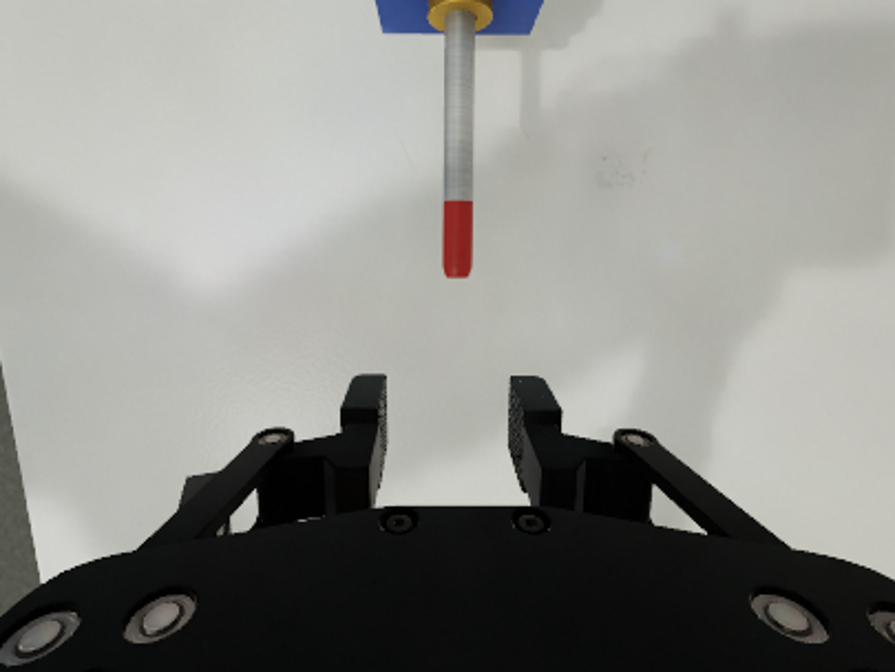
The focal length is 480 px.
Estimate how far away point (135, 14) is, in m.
0.23
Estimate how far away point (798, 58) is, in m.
0.22
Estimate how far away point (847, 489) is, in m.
0.22
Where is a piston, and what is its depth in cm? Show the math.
Location: (454, 222)
Endpoints: (457, 278), (460, 8)
Size in the image = sqrt((460 - 457)**2 + (278 - 8)**2) = 270 px
True size ~ 6.9 cm
Depth = focal length * true size / size in the image = 480 * 6.9 / 270 = 12.3 cm
